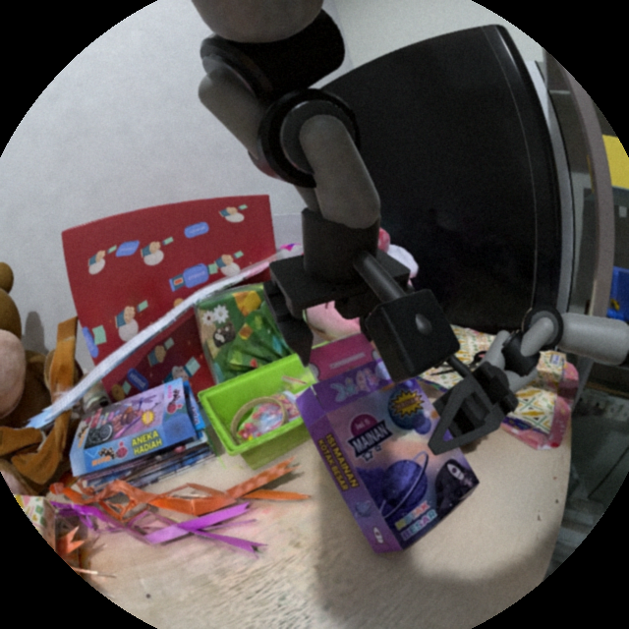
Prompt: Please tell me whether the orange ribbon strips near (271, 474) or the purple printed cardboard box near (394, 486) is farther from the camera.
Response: The orange ribbon strips

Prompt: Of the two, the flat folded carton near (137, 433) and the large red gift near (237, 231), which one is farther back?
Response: The large red gift

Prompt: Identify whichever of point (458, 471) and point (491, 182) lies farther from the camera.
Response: Point (491, 182)

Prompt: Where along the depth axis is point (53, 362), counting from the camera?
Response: 226 mm

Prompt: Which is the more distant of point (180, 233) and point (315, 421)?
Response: Point (180, 233)

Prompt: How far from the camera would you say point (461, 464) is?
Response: 168 mm

